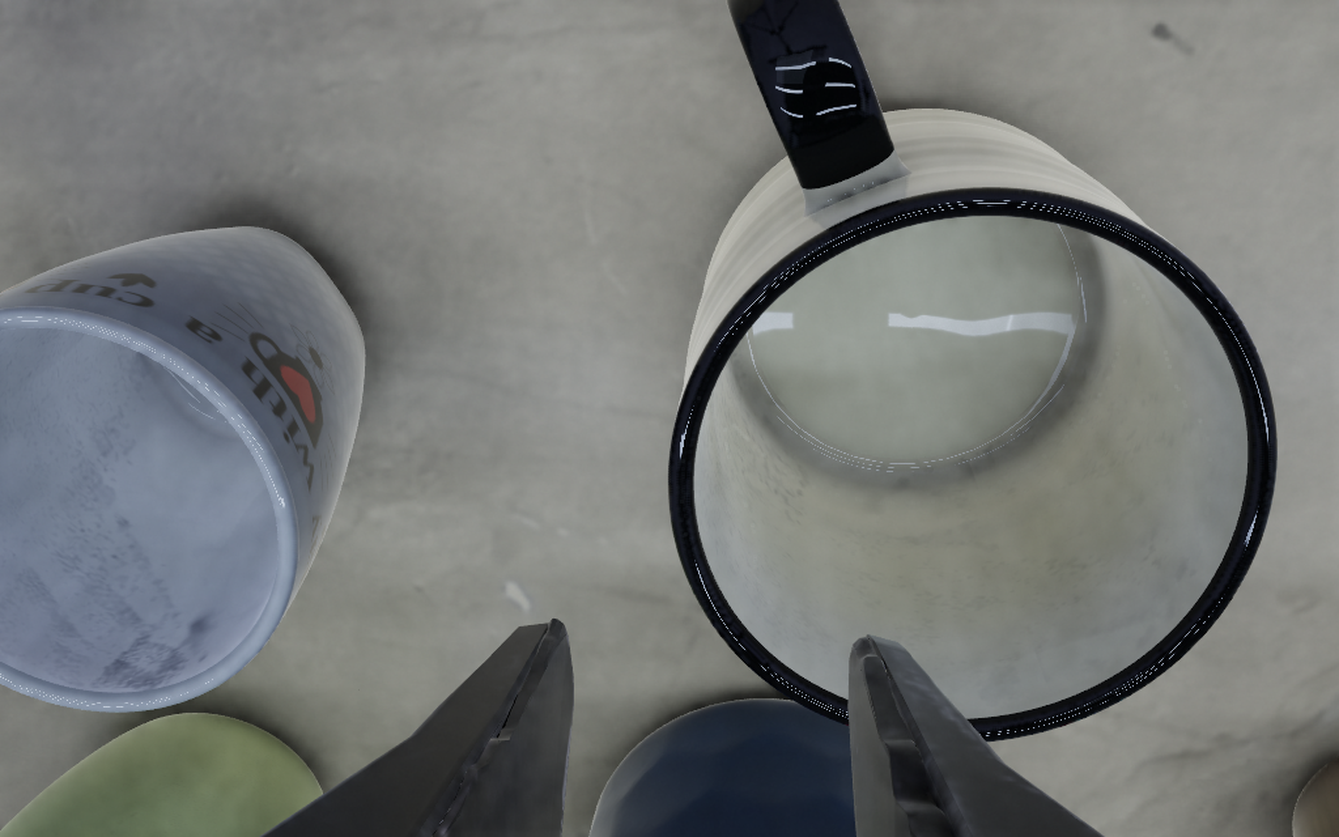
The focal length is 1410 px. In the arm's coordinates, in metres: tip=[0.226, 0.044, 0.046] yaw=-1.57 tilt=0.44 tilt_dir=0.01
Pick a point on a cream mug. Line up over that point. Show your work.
Cream mug: at (949, 339)
Spot straight below the gripper: (724, 350)
Error right in the picture ≈ 0.044 m
Error up in the picture ≈ -0.021 m
Picture right, in the arm's axes = (cos(yaw), sin(yaw)) = (cos(-1.57), sin(-1.57)) = (0.001, -1.000)
Picture up, in the arm's axes = (-sin(yaw), cos(yaw)) = (1.000, 0.001)
Move = error right × picture right + error up × picture up = 0.044 × (0.001, -1.000) + (-0.021) × (1.000, 0.001) = (-0.021, -0.044) m
Goal = tip + move = (0.226, 0.044) + (-0.021, -0.044) = (0.205, 0.000) m
Length of the move = √((-0.021)² + (-0.044)²) = 0.049 m
Lined up before moving (within 0.02 m)? 0.049 ≥ 0.02, so no
